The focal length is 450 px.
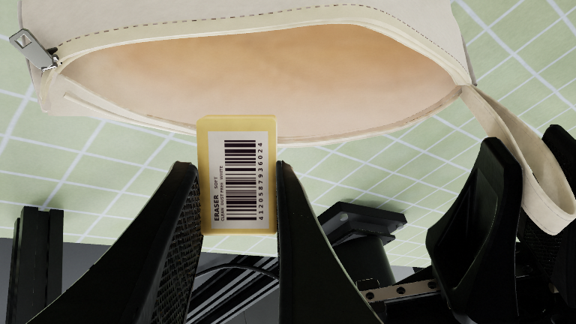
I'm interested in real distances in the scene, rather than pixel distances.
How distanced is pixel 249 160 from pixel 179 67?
11.4cm

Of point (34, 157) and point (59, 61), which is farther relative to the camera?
point (34, 157)

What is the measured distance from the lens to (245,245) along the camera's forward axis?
532mm

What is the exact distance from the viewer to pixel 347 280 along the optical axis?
0.085 metres

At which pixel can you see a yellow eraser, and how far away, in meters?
(221, 148), 0.121 meters

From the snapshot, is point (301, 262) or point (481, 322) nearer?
point (301, 262)

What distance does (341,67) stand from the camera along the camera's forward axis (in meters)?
0.250

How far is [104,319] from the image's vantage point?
0.076 m

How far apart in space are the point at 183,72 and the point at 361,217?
347mm

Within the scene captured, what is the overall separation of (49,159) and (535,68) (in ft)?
1.288

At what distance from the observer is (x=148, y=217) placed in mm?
100

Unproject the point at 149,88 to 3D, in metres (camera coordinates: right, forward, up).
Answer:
(-0.059, 0.191, 0.031)

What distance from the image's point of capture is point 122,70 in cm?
18.8

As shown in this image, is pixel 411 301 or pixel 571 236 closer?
pixel 571 236

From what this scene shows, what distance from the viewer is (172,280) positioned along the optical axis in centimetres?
10.1

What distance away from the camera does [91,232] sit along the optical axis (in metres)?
0.419

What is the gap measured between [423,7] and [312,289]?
158 mm

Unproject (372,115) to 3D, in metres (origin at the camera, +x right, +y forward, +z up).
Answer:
(0.042, 0.224, 0.023)
